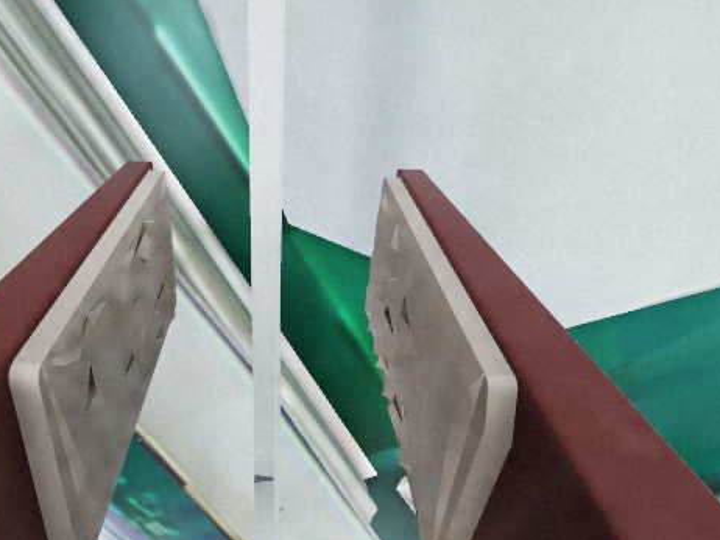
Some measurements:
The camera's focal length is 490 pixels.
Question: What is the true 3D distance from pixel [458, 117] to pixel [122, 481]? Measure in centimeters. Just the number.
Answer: 28.2

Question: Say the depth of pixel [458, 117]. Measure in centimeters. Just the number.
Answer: 19.8

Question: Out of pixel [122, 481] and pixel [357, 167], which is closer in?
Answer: pixel [357, 167]

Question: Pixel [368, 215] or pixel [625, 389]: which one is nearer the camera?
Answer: pixel [368, 215]

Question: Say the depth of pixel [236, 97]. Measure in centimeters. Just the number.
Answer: 18.3

